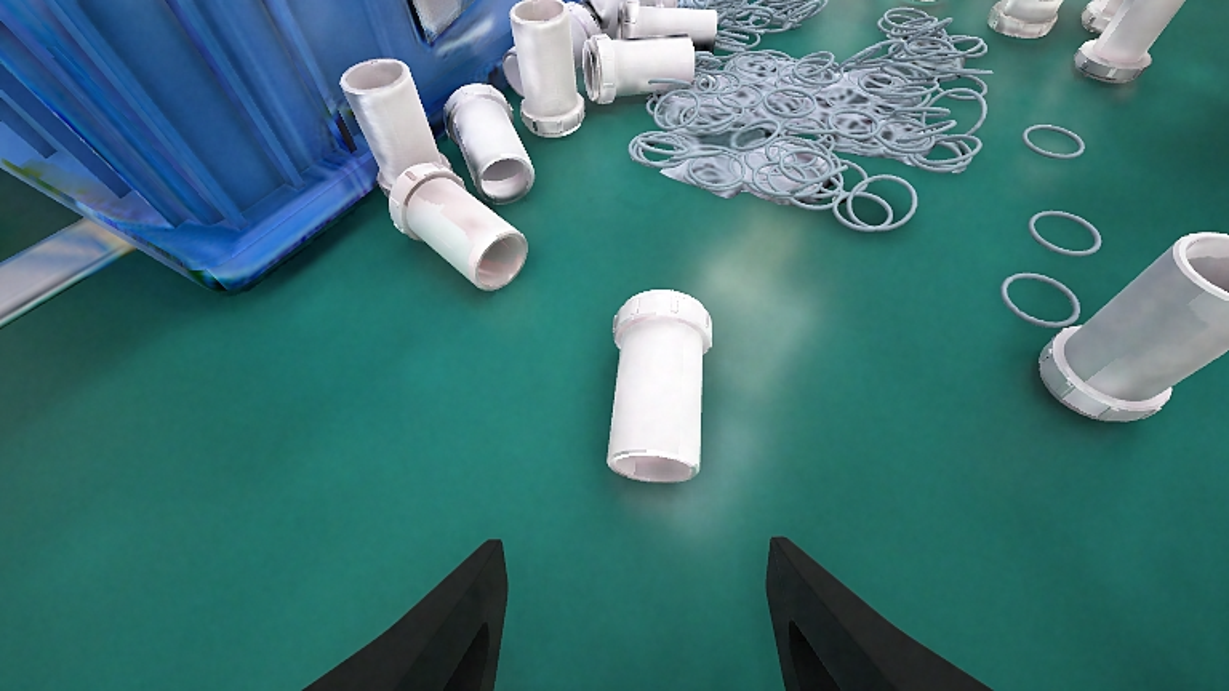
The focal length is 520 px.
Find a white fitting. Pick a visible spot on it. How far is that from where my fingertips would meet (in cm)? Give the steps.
Where the fingertips would meet: pixel (635, 562), depth ≈ 10.6 cm
White fitting: pixel (664, 368), depth ≈ 14.1 cm
Forward = object depth − fingertip depth = 14.1 − 10.6 = 3.5 cm
Right of the fingertips ≈ 0.9 cm
Down from the fingertips ≈ -3.8 cm
Total distance = √(forward² + right² + down²) = √(3.5² + 0.9² + (-3.8)²) = 5.2 cm
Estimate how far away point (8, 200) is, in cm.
26.6
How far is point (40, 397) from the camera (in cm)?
17.5
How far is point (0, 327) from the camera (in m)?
0.198
